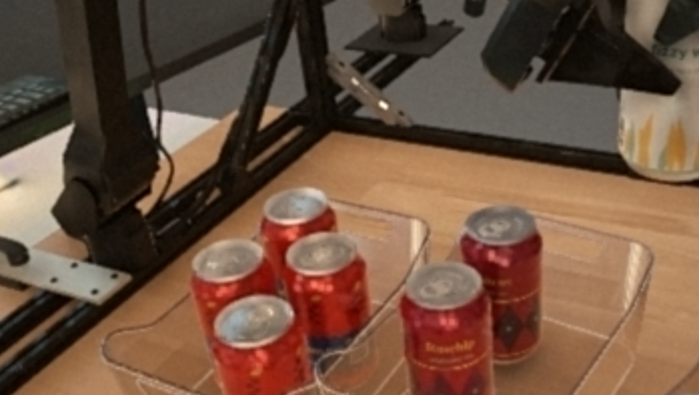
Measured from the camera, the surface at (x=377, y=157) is 106 cm away.
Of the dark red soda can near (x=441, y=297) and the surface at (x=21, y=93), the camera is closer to the dark red soda can near (x=441, y=297).
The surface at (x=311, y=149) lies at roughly 110 cm from the camera.
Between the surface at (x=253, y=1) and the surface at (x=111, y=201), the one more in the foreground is the surface at (x=111, y=201).
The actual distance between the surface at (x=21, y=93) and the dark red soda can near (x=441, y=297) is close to 88 cm.
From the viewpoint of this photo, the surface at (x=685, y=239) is 83 cm away.
